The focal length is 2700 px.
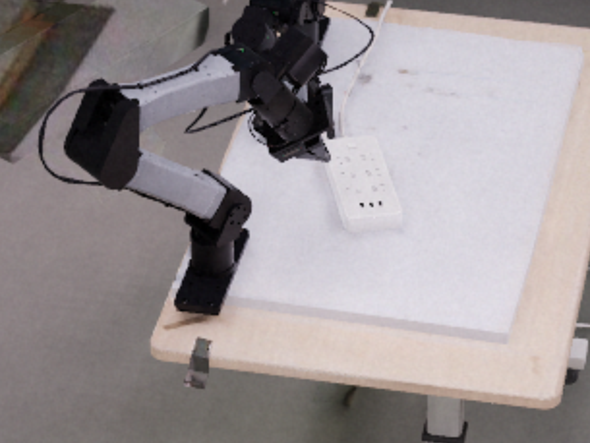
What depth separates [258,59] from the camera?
149.15 inches

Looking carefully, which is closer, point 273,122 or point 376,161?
point 273,122

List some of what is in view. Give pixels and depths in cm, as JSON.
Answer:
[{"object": "white power strip", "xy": [372, 206], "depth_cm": 406.9}]

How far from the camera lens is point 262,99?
3.808 m

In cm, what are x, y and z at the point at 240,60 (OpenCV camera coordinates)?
(-7.6, -22.6, 378.8)

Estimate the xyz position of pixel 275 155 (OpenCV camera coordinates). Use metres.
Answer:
(-0.028, -0.096, 3.930)

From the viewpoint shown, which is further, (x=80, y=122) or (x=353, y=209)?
(x=353, y=209)

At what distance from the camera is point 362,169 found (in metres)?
4.146

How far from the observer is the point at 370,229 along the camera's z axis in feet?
13.321

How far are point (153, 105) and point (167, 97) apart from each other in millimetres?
25

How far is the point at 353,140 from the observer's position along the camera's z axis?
4211 mm

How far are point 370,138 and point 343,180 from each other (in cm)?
12.4

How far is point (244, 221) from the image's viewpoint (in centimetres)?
390.3

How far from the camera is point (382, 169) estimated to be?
4146 millimetres

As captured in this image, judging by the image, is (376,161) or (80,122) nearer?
(80,122)

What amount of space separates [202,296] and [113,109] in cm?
37.4

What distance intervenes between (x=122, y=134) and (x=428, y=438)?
0.709m

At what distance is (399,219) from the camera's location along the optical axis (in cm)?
406.0
